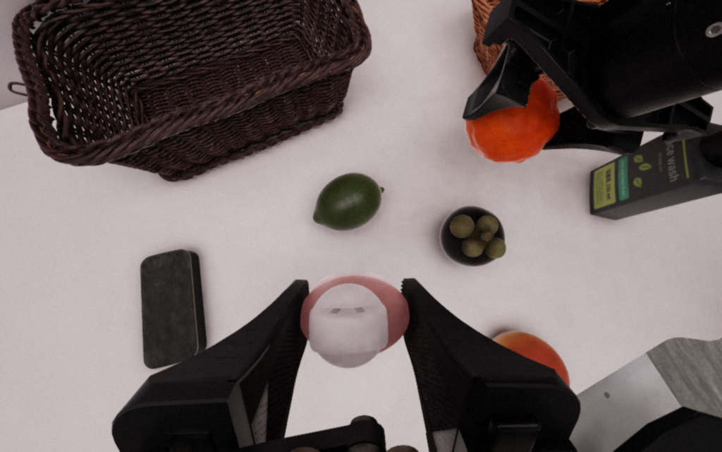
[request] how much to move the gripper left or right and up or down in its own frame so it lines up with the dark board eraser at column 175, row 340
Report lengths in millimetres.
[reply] Left: 176 millimetres and down: 115 millimetres.
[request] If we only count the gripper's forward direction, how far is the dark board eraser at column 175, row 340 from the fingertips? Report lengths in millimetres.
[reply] 87 millimetres.
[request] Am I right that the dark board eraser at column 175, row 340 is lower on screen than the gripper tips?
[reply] Yes.
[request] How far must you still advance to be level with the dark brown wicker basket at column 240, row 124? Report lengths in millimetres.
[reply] 171 millimetres.
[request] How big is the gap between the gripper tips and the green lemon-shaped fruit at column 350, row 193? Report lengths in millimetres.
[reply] 133 millimetres.
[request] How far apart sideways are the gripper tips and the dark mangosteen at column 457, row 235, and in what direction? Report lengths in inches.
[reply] Right: 3.8 inches.
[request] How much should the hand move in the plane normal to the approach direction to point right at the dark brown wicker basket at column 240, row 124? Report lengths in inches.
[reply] Left: 4.5 inches and up: 3.2 inches.
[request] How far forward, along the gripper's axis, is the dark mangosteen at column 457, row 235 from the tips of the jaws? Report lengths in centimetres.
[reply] 11.3 centimetres.
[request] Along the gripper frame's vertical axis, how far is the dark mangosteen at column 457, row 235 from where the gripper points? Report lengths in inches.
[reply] Down: 0.7 inches.
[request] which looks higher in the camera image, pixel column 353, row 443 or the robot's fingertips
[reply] The robot's fingertips.
